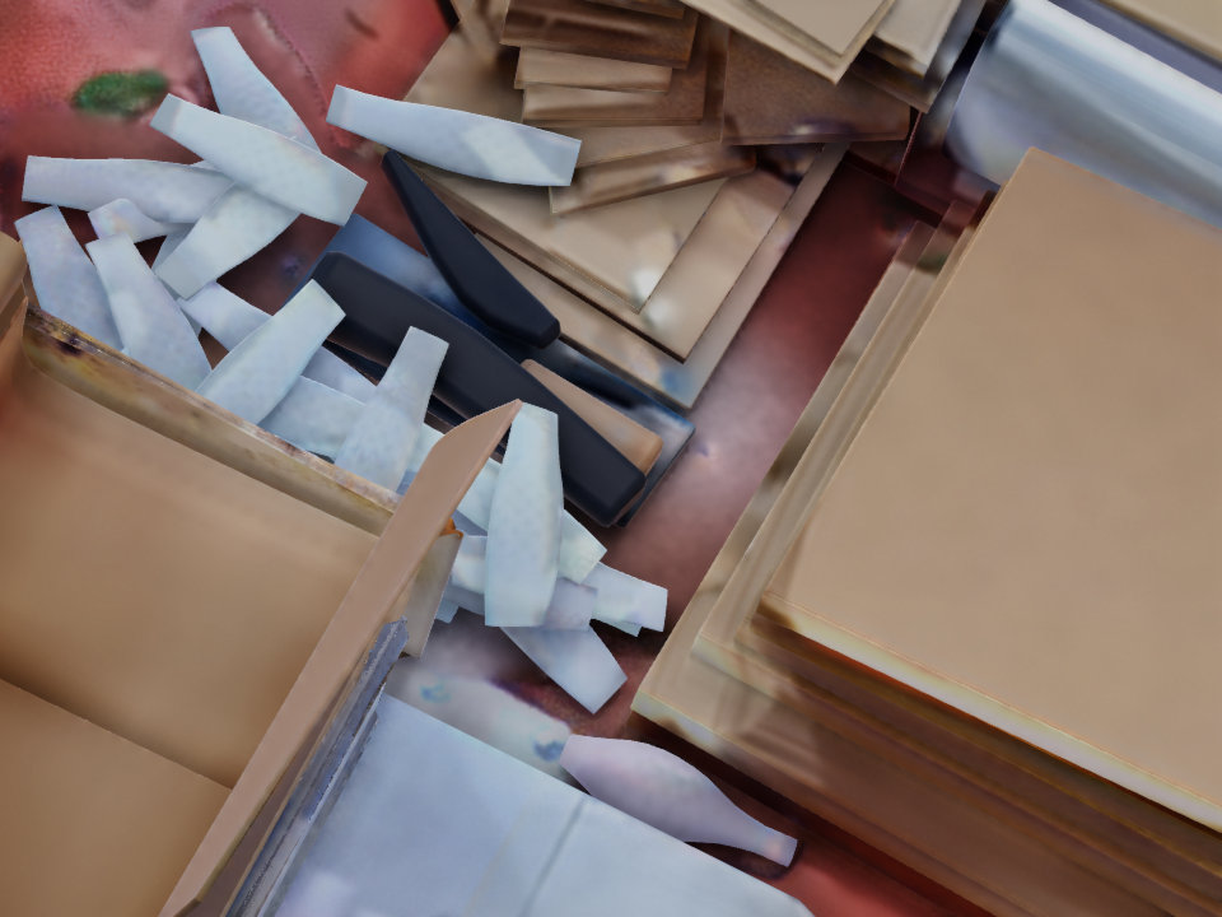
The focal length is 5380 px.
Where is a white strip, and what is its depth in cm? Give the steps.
Position in the image: (485, 147)
Edge pixels: (328, 112), (575, 167)
Size in pixels = √((575 - 328)² + (167 - 112)²) = 253 px
Physical size ≈ 9.1 cm
Depth = focal length · physical size / size in pixels = 5380 · 9.1 / 253 = 193.5 cm
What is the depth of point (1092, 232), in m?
1.874
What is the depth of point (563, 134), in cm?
194.5
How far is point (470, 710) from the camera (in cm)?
186.2
